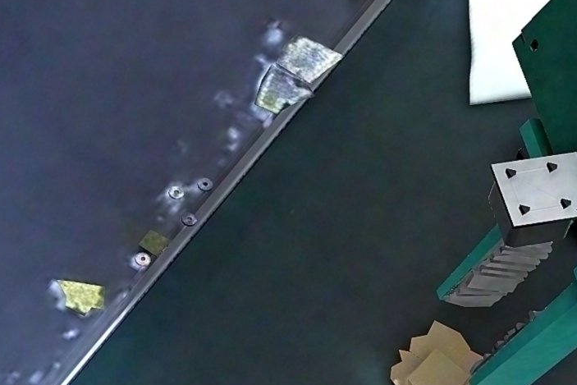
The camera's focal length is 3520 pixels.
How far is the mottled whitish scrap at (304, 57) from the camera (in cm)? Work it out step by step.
Actual size ≈ 2.0 cm
Edge pixels: (283, 47), (326, 69)
Size in the image = sqrt((326 - 283)^2 + (69 - 47)^2) = 48 px
Depth = focal length * actual size / size in the image = 3520 * 2.0 / 48 = 146.7 cm
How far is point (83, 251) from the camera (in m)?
1.337
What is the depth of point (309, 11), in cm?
143.2
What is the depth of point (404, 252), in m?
1.403
